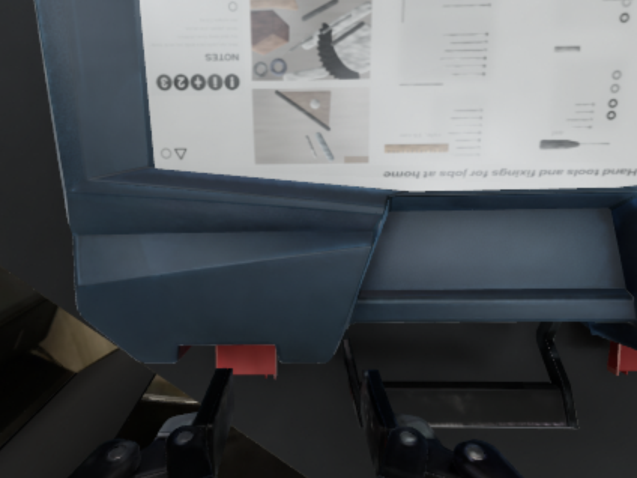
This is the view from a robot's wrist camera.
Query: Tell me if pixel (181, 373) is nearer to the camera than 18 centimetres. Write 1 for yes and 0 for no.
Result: 0
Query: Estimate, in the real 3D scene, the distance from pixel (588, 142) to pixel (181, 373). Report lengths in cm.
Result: Estimated: 27.0 centimetres.
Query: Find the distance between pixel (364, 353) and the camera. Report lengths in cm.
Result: The camera is 26.7 centimetres from pixel (364, 353).
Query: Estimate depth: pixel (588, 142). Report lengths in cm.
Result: 15.0 centimetres, roughly.
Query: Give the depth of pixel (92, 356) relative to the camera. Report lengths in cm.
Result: Somewhere near 105.9 centimetres.
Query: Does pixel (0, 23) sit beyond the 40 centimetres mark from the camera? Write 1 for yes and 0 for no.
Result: 0
